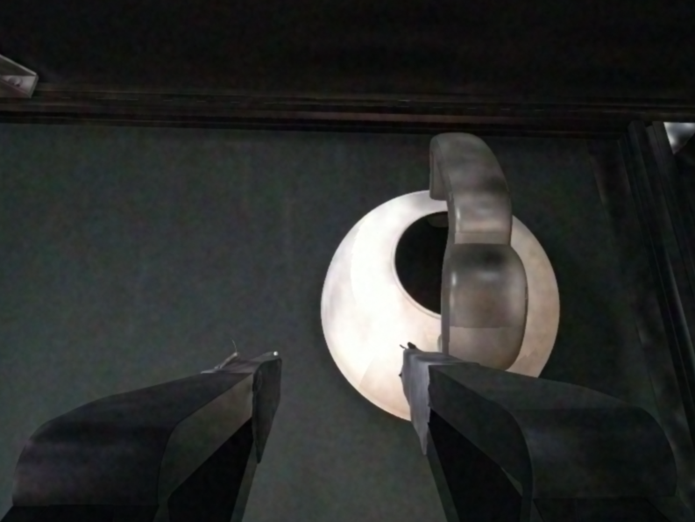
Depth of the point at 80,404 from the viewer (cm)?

About 27.2 cm

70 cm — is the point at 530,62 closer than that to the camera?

Yes

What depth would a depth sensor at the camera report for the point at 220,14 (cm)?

About 30.2 cm

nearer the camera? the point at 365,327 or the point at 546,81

The point at 365,327

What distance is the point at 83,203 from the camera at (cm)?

About 32.6 cm

